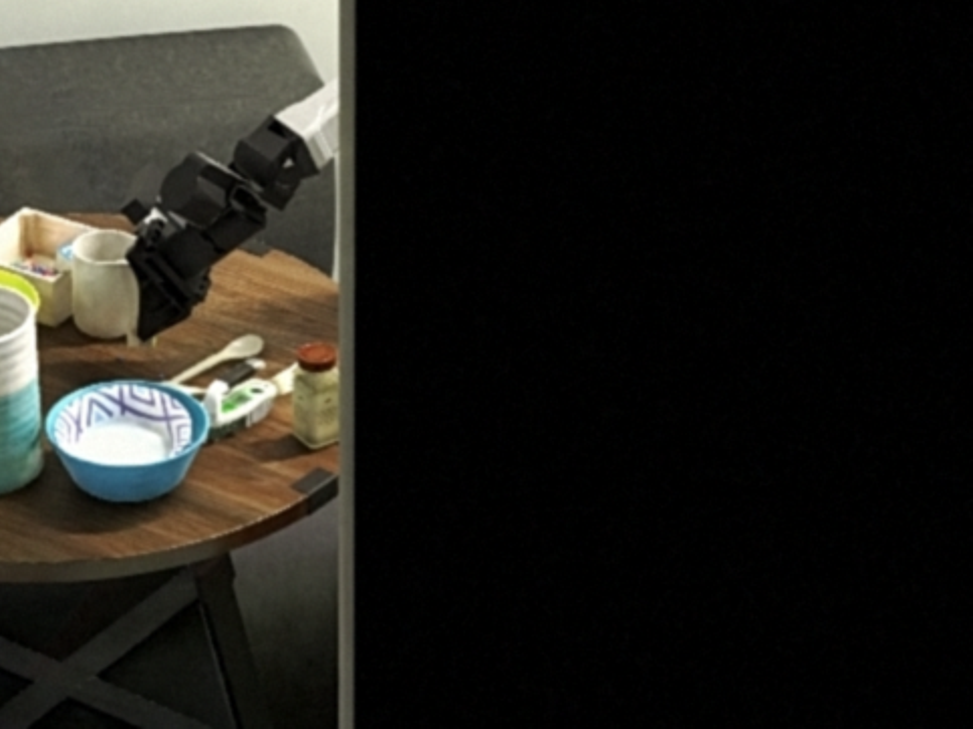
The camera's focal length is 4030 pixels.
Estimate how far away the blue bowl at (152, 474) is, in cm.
431.8
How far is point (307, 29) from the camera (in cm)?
604.6
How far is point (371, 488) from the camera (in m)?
2.718
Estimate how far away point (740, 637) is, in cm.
284.4
